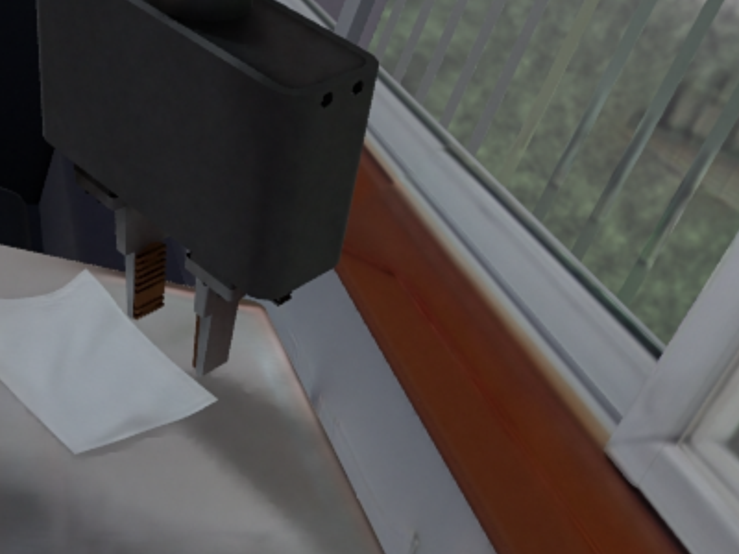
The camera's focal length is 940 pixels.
(1) I want to know how far the white cloth at (x=108, y=373) is from the camera.
Solution: 45.0 cm
(2) Between the spot at (x=82, y=120) and the spot at (x=320, y=150), which is at greater depth?
Solution: the spot at (x=82, y=120)
(3) Range to the spot at (x=278, y=481)?
Solution: 44.1 cm
(4) What's the camera's distance to the spot at (x=13, y=172)?
Solution: 173.6 cm
(5) Checking: how far is the white cloth at (x=108, y=373) from the spot at (x=82, y=120)?
Solution: 14.0 cm
